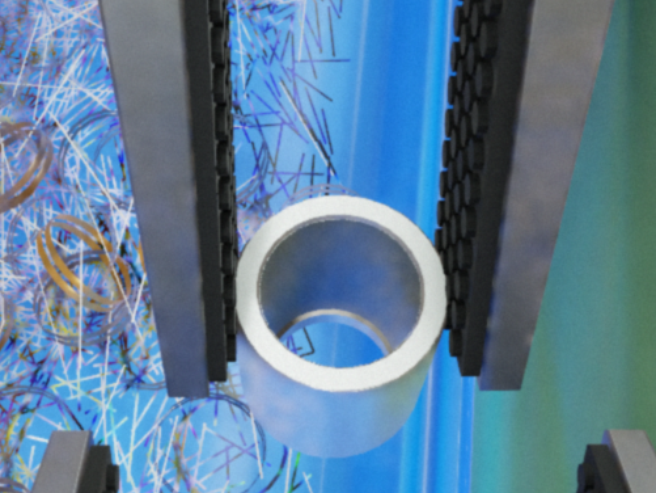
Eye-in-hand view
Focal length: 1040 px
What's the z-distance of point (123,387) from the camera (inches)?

9.5 in

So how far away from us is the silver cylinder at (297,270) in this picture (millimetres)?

133 mm

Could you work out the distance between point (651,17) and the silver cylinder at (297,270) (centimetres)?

22.0 cm

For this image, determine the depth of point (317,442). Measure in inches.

5.2 in

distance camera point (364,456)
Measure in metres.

0.226 m

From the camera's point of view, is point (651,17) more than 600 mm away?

nope

